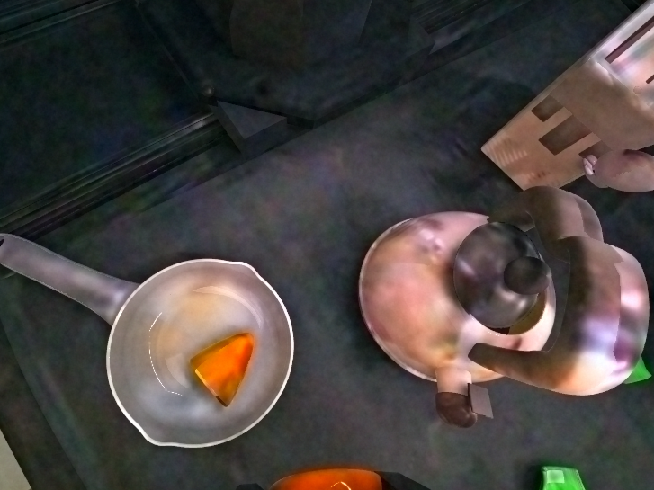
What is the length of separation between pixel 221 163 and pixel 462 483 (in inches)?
12.31

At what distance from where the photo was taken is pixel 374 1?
0.834 feet

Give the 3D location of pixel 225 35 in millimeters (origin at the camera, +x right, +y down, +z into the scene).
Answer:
(-78, -146, 200)

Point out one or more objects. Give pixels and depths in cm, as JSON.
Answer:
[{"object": "food wedge", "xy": [210, 366], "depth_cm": 14.4}, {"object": "kettle", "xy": [416, 298], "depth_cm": 16.5}, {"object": "frying pan", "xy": [183, 409], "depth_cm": 15.7}, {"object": "slanted block", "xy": [588, 115], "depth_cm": 22.3}]

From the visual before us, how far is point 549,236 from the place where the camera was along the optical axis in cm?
14.2

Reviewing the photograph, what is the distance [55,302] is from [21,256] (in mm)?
47

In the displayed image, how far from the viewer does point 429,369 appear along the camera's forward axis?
0.174 m

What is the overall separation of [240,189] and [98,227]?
0.379 ft

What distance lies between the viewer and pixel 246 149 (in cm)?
20.1

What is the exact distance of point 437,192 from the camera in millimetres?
272

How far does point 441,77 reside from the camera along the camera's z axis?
12.45 inches

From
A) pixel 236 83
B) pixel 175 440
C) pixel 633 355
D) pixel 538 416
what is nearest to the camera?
pixel 633 355

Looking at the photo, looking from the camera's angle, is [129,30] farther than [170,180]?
Yes

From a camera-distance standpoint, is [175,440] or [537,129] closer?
[175,440]

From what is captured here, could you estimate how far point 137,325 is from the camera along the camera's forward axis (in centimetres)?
16.1

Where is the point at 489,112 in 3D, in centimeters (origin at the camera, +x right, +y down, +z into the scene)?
(15.3, -12.7, 31.8)

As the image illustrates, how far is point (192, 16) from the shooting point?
20.8 centimetres

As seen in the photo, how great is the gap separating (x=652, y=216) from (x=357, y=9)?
34.2 centimetres
